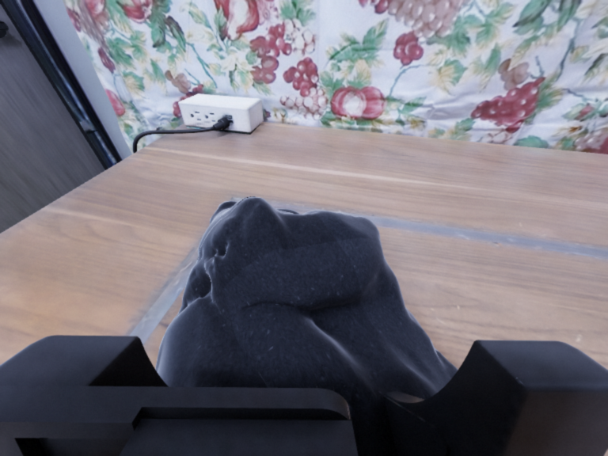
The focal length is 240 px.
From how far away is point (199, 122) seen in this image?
455 millimetres

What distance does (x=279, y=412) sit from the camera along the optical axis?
3.3cm

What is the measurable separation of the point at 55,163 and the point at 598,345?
1.91 metres

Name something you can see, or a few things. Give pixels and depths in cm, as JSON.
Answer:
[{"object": "white power strip box", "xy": [199, 108], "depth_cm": 43.8}]

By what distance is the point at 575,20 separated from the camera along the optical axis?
12.24 inches

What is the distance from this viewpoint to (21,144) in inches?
43.61

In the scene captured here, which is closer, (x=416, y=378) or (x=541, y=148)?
(x=416, y=378)

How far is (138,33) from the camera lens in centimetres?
43.8

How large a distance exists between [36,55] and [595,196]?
1976 mm

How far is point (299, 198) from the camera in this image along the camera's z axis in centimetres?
30.4

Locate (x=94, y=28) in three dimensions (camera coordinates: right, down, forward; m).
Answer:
(-0.386, -0.367, 0.436)

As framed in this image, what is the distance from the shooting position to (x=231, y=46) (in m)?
0.43

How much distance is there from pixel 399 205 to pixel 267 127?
0.32 m

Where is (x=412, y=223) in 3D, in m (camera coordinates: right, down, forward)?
(0.125, -0.005, 0.271)

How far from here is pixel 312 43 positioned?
1.319 feet

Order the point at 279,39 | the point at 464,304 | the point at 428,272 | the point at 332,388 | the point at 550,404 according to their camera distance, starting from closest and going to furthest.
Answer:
the point at 550,404 < the point at 332,388 < the point at 464,304 < the point at 428,272 < the point at 279,39

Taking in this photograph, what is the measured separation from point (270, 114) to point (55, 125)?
1.44 metres

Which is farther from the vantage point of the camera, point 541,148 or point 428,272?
point 541,148
